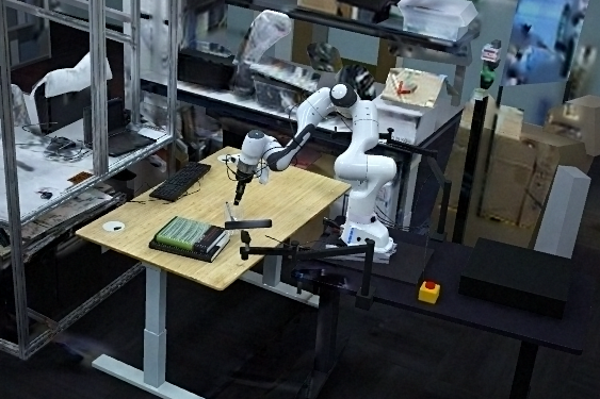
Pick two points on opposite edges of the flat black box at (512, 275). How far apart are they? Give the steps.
Physical span ~ 41.9 cm
Endpoints: (465, 264), (568, 290)
Apparent span = sqrt((568 - 465)**2 + (290 - 264)**2) = 106 px
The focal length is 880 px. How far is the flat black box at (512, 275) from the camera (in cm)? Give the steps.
Depth = focal length * physical span / apparent span = 880 * 41.9 / 106 = 347.8 cm
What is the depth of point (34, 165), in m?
4.344
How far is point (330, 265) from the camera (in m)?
3.694
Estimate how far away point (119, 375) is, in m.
4.054
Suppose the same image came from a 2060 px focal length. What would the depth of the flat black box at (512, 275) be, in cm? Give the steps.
Depth = focal length * physical span / apparent span = 2060 * 41.9 / 106 = 814.3 cm
